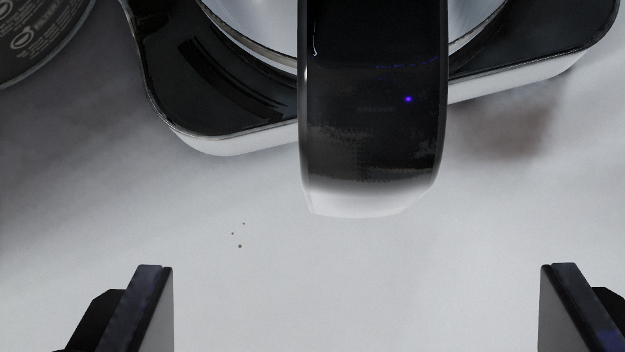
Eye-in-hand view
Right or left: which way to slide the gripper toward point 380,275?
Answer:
Going by the photo, right.
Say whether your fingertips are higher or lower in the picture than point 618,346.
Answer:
The fingertips are higher in the picture.
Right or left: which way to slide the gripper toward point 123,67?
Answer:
Going by the photo, left.
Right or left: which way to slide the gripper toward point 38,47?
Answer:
Going by the photo, left.
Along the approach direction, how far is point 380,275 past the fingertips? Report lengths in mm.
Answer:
Still 159 mm.
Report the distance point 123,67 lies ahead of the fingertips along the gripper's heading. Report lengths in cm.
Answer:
Around 19.9 cm to go.
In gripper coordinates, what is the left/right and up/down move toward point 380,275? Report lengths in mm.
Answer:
Move the gripper 16 mm to the right and 72 mm down.
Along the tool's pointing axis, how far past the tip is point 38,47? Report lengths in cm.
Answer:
18.7 cm ahead.
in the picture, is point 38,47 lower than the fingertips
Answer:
No.
